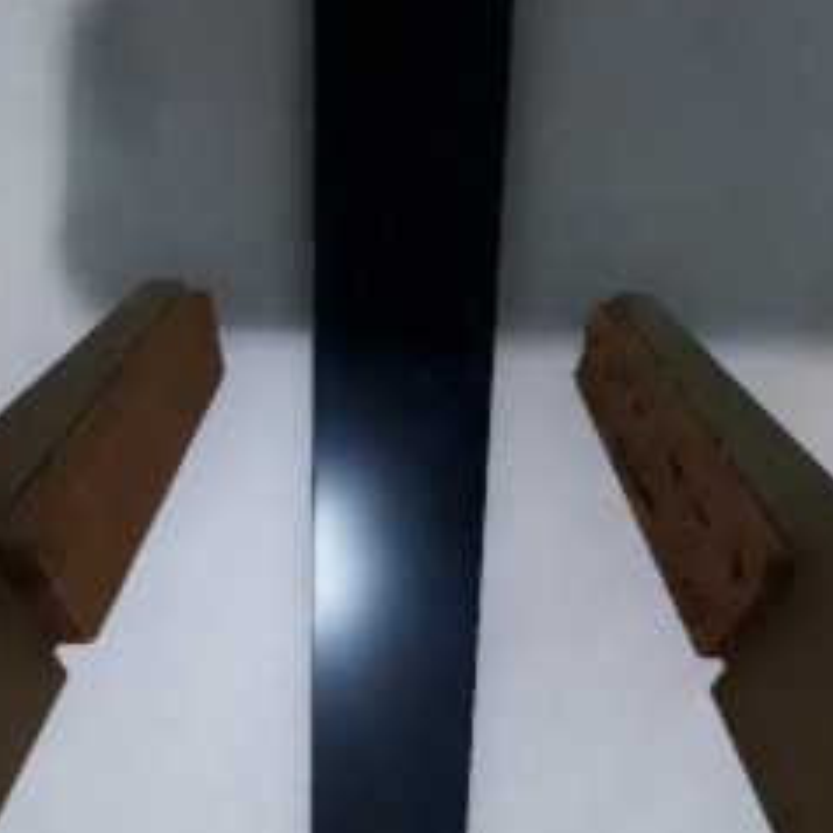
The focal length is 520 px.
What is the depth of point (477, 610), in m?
0.09
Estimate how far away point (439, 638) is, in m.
0.09
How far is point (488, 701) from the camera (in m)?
0.10
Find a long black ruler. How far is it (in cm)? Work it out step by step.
Pixel: (418, 477)
Edge pixels: (312, 352), (493, 354)
Size in the image = sqrt((493 - 312)^2 + (354 - 352)^2) = 181 px
Real size ≈ 2.9 cm
Depth = focal length * real size / size in the image = 520 * 2.9 / 181 = 8.3 cm
